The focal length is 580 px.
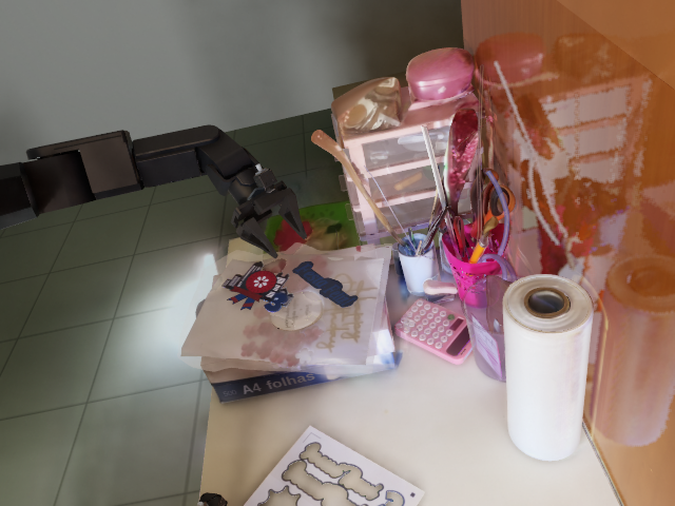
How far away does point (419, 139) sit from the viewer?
3.299ft

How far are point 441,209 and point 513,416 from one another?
1.233 feet

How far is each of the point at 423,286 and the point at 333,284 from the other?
18.5 centimetres

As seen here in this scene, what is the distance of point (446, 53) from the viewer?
1.025 metres

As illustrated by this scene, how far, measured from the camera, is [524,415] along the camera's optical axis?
0.751m

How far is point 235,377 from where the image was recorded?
942 mm

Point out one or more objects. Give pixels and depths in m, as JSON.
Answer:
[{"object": "white roll", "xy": [563, 323], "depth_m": 0.640}, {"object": "shiny beige pouch", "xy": [383, 103], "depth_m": 0.998}]

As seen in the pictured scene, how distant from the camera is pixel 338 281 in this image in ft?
3.161

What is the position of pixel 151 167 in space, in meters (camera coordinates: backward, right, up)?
(-0.998, -0.320, 0.148)

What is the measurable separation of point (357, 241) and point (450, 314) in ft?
0.911

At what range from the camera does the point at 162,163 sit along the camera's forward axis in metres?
1.001

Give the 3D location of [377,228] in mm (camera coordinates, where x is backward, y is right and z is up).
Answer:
(-1106, 75, 47)

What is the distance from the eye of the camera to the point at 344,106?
102.8 cm

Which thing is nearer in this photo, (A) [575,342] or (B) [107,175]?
(A) [575,342]

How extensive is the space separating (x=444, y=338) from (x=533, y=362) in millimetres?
307

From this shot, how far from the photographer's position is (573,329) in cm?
62.9
